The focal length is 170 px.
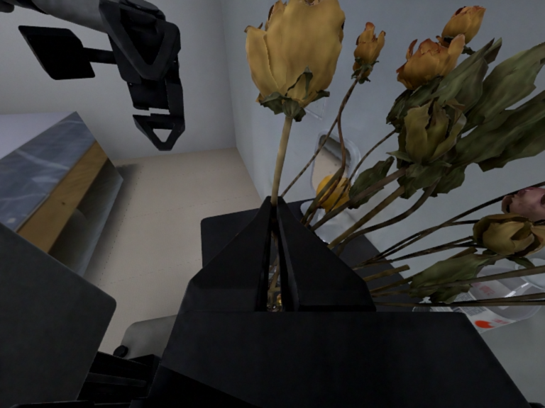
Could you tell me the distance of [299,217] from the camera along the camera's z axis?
0.547m

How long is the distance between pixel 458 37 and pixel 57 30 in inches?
13.80

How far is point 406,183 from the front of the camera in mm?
87

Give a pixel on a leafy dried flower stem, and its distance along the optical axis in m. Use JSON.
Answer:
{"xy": [522, 134], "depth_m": 0.063}

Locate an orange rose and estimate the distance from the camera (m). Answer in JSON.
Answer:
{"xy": [371, 53], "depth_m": 0.098}

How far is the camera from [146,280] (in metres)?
1.113

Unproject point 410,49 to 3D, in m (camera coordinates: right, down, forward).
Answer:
(0.069, -0.078, 0.087)

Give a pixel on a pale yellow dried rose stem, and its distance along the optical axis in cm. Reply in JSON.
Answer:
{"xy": [308, 57], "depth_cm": 5.8}

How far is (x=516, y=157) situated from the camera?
0.218 ft

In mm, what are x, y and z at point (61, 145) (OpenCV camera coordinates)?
(-1471, -408, 1211)

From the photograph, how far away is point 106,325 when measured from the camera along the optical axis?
0.311 m

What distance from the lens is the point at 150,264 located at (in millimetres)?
1192

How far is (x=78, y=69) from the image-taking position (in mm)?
209

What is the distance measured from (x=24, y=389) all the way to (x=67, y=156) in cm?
166.4

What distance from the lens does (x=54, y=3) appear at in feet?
0.872

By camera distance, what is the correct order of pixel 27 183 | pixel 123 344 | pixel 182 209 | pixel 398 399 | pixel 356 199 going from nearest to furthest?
1. pixel 398 399
2. pixel 356 199
3. pixel 123 344
4. pixel 27 183
5. pixel 182 209

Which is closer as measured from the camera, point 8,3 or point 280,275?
point 280,275

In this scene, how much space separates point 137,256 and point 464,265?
5.247ft

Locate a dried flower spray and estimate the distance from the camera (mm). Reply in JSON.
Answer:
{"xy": [527, 225], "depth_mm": 59}

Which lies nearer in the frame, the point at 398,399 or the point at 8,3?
the point at 398,399

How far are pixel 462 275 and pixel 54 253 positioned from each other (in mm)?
1601
